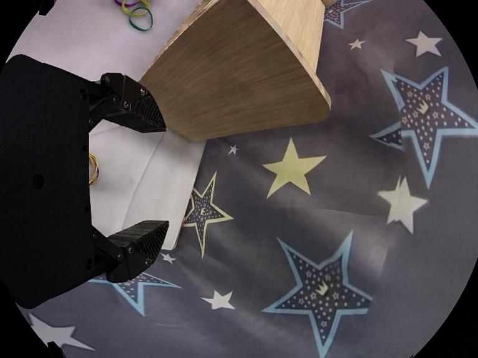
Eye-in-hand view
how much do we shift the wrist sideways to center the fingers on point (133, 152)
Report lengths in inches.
left: 6.9
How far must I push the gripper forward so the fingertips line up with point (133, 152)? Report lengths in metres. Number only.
0.214
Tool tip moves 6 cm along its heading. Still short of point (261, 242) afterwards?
yes
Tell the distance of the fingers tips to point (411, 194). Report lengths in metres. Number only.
0.283
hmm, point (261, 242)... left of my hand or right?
right
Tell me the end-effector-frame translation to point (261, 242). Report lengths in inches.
right: 4.0, down: 4.4 and forward: 5.8
